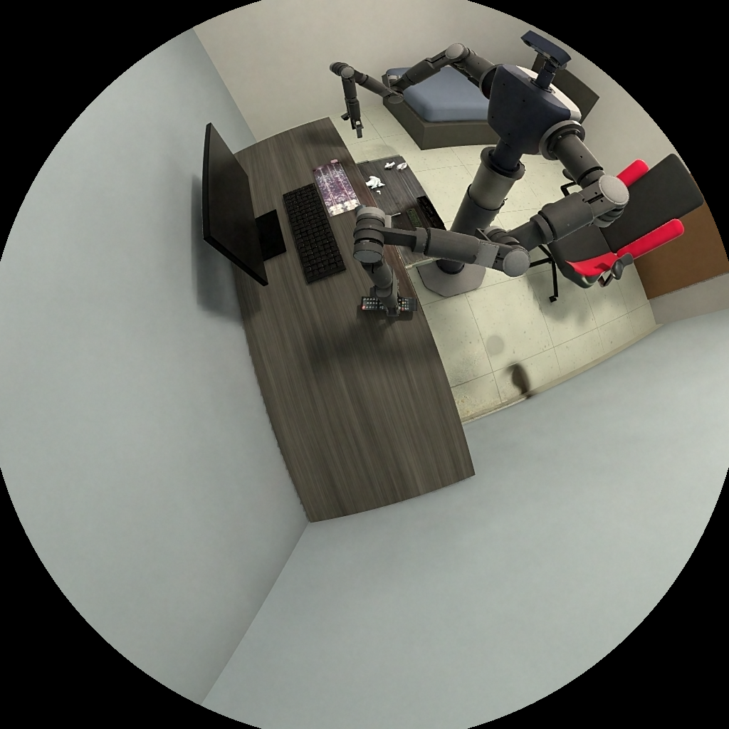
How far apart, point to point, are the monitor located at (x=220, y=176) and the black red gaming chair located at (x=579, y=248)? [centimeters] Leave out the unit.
183.6
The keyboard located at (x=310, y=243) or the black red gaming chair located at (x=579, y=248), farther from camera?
black red gaming chair
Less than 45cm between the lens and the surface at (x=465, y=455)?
No
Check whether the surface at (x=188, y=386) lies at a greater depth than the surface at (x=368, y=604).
Yes
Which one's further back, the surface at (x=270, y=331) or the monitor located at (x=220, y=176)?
surface at (x=270, y=331)
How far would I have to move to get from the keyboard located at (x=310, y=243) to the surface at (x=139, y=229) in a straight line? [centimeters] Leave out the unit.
57.3
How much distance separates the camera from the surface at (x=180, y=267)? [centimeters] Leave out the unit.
55.3
